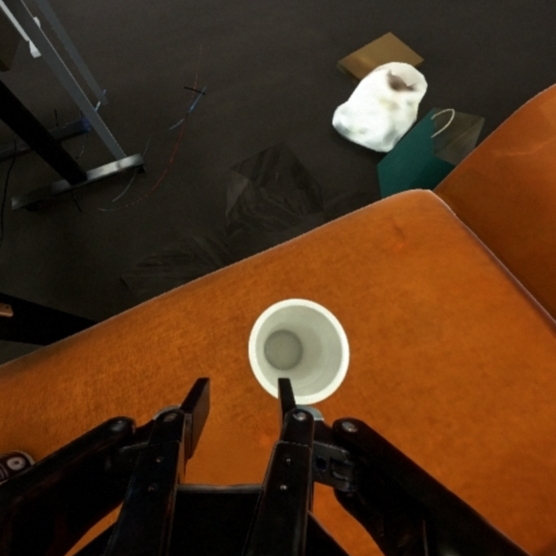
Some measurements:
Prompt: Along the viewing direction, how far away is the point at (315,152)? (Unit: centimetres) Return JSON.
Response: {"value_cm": 115.9}

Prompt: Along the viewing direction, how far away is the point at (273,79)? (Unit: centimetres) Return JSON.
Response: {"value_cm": 141.3}

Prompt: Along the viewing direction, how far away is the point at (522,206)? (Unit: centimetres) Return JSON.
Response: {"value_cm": 40.3}

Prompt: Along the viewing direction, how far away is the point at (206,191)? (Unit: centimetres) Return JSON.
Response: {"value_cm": 104.6}

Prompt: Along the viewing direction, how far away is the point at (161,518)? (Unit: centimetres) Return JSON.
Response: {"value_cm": 4.8}

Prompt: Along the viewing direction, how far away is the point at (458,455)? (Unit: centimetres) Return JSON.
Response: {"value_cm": 32.1}

